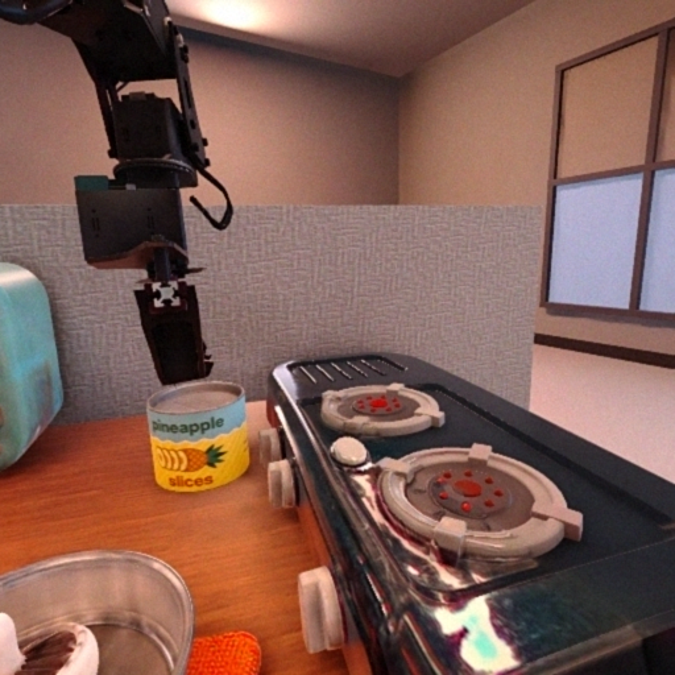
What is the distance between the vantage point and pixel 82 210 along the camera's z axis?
20.0 centimetres

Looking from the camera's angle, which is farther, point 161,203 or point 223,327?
point 223,327

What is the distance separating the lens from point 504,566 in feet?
0.494

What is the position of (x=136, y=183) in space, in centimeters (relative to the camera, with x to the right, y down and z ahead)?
(-9.9, -7.5, 20.7)

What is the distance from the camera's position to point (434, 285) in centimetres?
49.1

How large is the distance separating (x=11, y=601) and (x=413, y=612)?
148 mm

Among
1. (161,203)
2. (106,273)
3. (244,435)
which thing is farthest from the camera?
(106,273)

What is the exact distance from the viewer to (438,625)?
12.3 centimetres

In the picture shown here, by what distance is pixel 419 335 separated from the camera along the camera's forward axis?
1.632 ft

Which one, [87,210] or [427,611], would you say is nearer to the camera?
[427,611]

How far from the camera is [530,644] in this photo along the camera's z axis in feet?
0.383

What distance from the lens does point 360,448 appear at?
0.228m

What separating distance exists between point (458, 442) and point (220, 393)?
7.01 inches

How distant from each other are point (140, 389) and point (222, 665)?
317mm

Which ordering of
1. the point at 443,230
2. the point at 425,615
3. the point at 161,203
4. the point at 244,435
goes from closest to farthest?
the point at 425,615 → the point at 161,203 → the point at 244,435 → the point at 443,230

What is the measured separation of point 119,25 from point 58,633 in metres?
0.235

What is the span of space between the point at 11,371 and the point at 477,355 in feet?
1.520

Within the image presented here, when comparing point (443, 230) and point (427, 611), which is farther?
point (443, 230)

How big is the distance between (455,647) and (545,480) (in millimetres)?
100

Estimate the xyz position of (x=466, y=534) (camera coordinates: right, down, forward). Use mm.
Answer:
(49, 75, 160)

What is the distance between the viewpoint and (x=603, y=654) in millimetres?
112

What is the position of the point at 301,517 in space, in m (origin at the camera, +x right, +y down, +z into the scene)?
(-0.020, 0.100, 0.234)

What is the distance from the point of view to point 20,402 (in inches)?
11.76
